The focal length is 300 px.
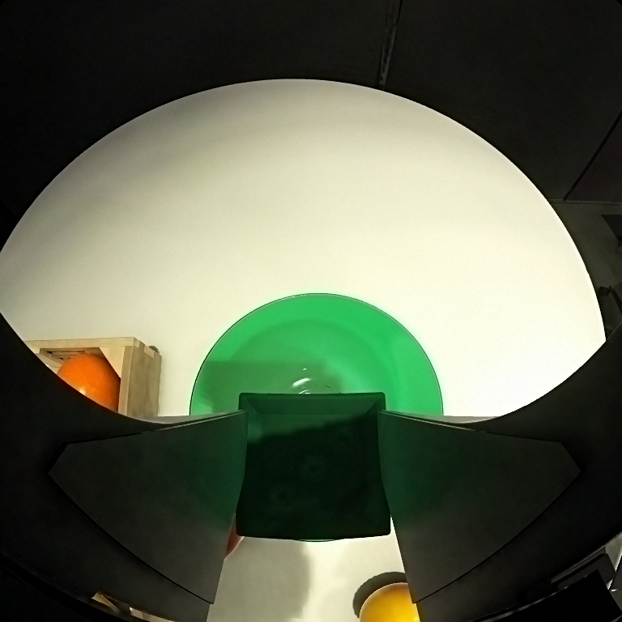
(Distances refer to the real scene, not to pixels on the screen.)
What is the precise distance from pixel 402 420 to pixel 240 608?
255mm

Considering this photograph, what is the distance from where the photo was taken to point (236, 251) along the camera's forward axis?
315 mm

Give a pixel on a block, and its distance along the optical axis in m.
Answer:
(334, 488), 0.092 m

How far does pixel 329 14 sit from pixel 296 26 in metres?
0.094

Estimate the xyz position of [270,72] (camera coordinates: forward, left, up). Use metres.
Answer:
(0.655, 0.113, 0.673)

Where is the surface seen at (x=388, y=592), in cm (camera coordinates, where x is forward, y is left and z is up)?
(14.7, -5.7, -20.8)

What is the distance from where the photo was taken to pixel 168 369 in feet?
0.846

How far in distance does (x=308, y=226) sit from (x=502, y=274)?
0.771 ft

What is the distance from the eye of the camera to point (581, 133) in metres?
0.891

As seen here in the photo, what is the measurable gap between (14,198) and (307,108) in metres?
1.166

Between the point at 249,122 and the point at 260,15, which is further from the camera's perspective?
the point at 260,15

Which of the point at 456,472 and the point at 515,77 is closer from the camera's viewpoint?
the point at 456,472

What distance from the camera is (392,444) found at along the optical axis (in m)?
0.082

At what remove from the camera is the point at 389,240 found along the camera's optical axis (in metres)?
0.320

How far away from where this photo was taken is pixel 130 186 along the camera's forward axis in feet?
1.241

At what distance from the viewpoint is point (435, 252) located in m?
0.314

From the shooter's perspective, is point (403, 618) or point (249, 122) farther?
point (249, 122)

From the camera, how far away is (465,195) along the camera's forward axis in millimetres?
358
